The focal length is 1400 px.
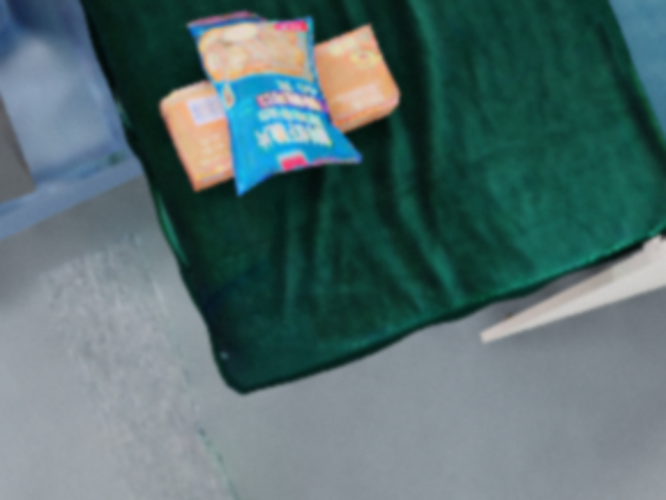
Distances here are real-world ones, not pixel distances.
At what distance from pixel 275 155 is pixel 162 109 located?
12.7 centimetres

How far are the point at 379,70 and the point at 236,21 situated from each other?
14.9 centimetres

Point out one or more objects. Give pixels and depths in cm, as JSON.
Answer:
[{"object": "orange cardboard box", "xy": [353, 54], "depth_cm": 140.3}, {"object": "blue snack bag", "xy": [282, 79], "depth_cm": 135.0}]

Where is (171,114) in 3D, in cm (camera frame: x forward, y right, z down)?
(137.9, -15.8, -13.3)

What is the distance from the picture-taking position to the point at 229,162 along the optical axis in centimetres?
137.6

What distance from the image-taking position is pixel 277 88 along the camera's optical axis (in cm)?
134.7

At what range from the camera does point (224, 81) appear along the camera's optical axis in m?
1.355

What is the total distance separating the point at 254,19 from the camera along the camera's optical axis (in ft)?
4.540

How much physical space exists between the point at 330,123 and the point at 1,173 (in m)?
0.502

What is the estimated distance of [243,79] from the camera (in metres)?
1.345

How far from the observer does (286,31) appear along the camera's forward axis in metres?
1.381

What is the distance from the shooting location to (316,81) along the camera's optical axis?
1.373 metres

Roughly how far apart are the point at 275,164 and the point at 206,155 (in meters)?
0.072

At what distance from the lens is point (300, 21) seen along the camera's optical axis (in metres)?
1.394

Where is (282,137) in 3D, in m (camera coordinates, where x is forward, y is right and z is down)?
(1.350, -0.049, -0.108)
